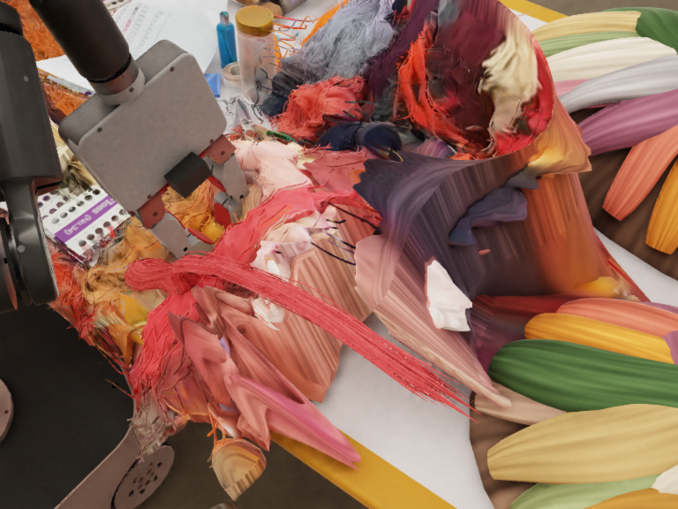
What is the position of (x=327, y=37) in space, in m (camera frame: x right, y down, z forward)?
(-0.018, -0.322, 1.043)

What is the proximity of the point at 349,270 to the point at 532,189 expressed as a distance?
0.725ft

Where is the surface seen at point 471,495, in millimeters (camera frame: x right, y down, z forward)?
(141, 255, 744)

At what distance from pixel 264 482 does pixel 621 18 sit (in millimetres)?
1026

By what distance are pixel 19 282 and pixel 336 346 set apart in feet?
1.295

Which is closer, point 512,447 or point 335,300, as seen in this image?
point 512,447

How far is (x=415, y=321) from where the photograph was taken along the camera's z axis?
721 mm

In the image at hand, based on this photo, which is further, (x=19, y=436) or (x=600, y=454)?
(x=19, y=436)

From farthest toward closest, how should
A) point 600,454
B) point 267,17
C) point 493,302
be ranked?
1. point 267,17
2. point 493,302
3. point 600,454

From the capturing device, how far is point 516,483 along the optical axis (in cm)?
71.6

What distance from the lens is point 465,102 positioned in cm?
87.2

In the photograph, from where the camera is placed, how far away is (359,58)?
101.6cm

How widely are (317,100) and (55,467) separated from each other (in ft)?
2.304

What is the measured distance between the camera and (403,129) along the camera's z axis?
946 millimetres

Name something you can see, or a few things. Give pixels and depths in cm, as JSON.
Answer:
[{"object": "pink thread skein", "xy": [341, 326], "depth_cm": 62.2}, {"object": "frosted bottle", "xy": [247, 60], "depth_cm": 107.4}]

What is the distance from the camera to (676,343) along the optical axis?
2.345 ft

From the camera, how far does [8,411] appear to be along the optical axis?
1.155m

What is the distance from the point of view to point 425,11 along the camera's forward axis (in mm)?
949
